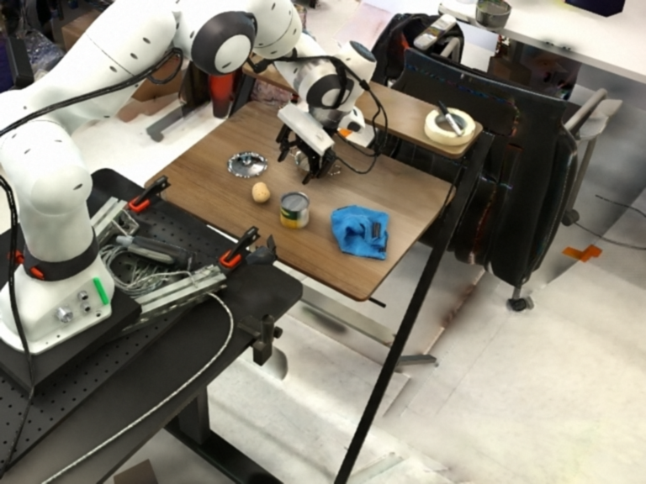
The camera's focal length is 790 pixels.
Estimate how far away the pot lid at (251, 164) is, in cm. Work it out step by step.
Real span ≈ 9.9 cm
Endpoints: (227, 164), (267, 164)
Span in pixels = 267 - 227 = 40 px
Distance = focal length · real span / span in pixels = 790 · 9.9 / 40 = 195.5 cm
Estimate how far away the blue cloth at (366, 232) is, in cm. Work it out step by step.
Real span ≈ 12.8 cm
Endpoints: (332, 226), (388, 236)
Span in pixels = √((388 - 332)² + (236 - 226)²) = 57 px
Distance = focal length · real span / span in pixels = 790 · 12.8 / 57 = 177.4 cm
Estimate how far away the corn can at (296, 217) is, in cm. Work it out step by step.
Real span ≈ 6.3 cm
Endpoints: (280, 217), (308, 217)
Span in pixels = 308 - 280 = 28 px
Distance = focal length · real span / span in pixels = 790 · 6.3 / 28 = 177.8 cm
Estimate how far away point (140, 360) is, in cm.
145.1
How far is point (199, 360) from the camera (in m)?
1.456
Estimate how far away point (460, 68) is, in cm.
219.6
